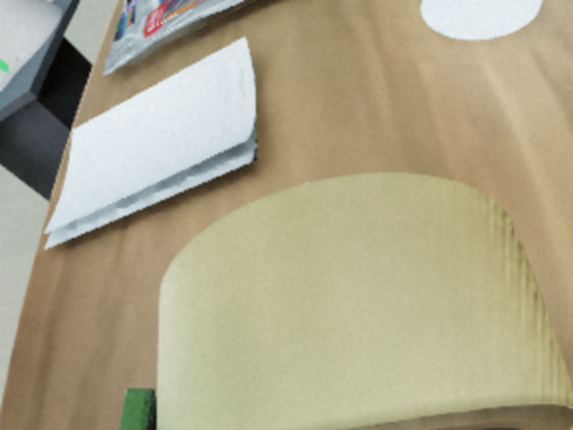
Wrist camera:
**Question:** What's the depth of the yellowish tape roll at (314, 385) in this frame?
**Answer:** 7.8 cm.

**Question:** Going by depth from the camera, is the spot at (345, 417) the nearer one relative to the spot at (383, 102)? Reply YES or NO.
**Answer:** YES.

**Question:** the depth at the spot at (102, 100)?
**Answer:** 40.4 cm.

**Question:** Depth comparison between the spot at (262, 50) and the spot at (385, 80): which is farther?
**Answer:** The spot at (262, 50).

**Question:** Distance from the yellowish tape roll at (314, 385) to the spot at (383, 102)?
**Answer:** 20.7 cm.

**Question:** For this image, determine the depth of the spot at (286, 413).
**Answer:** 7.7 cm.

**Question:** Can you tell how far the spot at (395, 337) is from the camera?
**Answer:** 8.0 cm.

